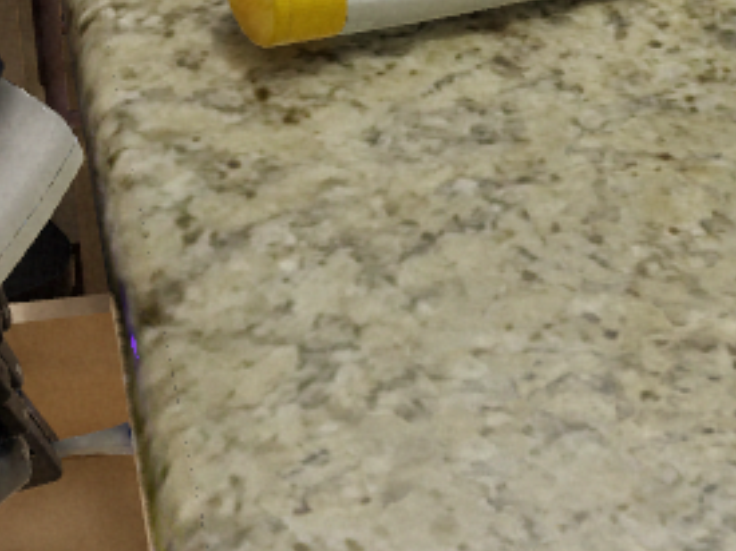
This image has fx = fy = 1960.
Comparing the spot at <579, 330> with the spot at <6, 250>, the object at greater depth is the spot at <579, 330>.
Taking depth into account, the spot at <560, 549> and the spot at <694, 327> are 9.5 cm apart.
Of the two, the spot at <124, 290> and the spot at <560, 549>, the farther is the spot at <124, 290>.
Judging by eye, the spot at <694, 327> is 54.9 cm from the camera.
From where the picture was taken, the spot at <673, 482> is about 50.2 cm away.
The camera is separated from the spot at <317, 389> by 52.5 cm.
